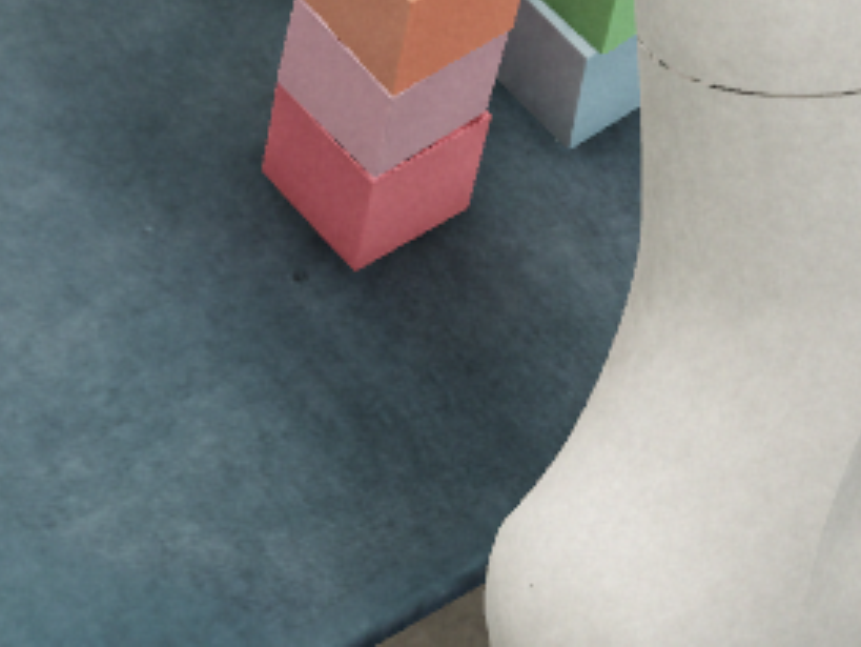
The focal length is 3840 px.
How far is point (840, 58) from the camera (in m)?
1.154
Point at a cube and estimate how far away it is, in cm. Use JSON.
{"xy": [335, 178], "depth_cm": 174.9}
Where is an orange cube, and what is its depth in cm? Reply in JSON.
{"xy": [414, 7], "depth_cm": 161.7}
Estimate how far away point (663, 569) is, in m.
1.218
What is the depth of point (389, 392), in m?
1.738
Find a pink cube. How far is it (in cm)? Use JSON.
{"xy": [357, 112], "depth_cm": 170.2}
